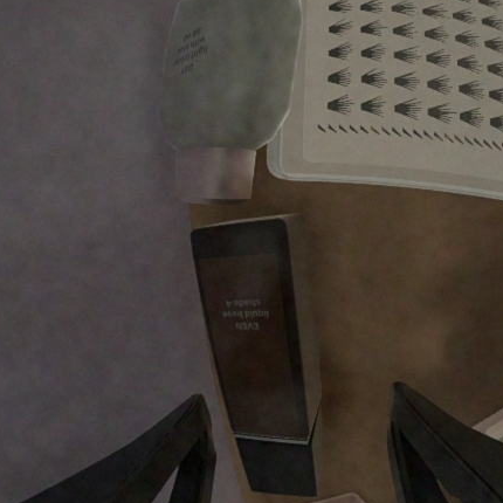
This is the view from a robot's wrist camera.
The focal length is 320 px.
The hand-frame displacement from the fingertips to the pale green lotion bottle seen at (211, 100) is 2.2 centimetres to the left, 8.9 centimetres up and 1.7 centimetres forward.
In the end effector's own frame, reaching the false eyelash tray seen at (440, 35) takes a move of 4.8 centimetres to the right, 11.8 centimetres up and 3.0 centimetres forward.
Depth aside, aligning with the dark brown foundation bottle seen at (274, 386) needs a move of 0.7 centimetres to the left and 0.2 centimetres up.
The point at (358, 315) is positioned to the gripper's right.
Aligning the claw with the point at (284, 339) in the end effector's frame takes 0.3 centimetres to the left and 2.0 centimetres up.
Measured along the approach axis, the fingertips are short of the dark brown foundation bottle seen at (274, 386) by 0.8 centimetres.
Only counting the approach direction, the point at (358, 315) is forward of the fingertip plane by 3.5 centimetres.
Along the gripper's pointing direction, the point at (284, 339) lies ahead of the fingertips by 1.0 centimetres.
